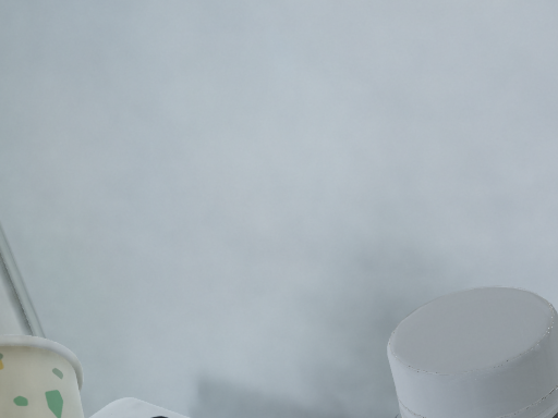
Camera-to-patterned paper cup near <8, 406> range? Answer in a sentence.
The depth is 0.38 meters.

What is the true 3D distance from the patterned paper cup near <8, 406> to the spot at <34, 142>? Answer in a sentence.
It's about 0.25 meters.

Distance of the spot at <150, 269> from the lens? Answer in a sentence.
The spot at <150, 269> sits about 0.59 meters away.

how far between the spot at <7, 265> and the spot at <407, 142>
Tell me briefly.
Around 0.37 meters.

